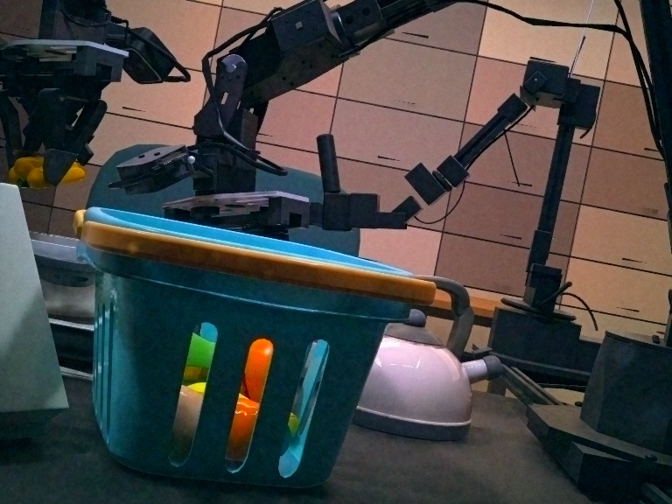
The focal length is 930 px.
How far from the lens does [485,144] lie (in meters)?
1.237

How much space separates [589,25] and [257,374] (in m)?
0.388

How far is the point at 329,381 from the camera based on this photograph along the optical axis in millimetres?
504

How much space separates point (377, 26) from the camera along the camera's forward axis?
31.05 inches

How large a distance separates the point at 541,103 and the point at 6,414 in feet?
3.127

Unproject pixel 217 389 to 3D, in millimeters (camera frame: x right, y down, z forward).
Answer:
(-62, 72, 486)

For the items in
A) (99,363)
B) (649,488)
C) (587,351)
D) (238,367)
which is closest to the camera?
(238,367)

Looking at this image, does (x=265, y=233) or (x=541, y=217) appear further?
(x=541, y=217)

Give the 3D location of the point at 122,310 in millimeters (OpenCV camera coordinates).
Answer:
(-111, 30, 483)

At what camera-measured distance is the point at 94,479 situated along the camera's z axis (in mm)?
471

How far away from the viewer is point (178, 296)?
18.51 inches

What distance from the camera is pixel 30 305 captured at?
51.5 cm

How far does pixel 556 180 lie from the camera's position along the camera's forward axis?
1.235 metres

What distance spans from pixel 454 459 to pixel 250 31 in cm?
39.6

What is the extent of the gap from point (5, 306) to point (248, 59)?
383mm

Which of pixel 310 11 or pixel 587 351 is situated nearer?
pixel 310 11

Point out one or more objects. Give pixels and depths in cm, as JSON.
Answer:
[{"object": "toy bell pepper", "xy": [34, 178], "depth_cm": 77.9}, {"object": "toy kettle", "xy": [401, 389], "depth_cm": 71.5}, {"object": "toy basket", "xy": [280, 297], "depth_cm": 47.1}]

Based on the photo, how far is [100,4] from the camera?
31.84 inches
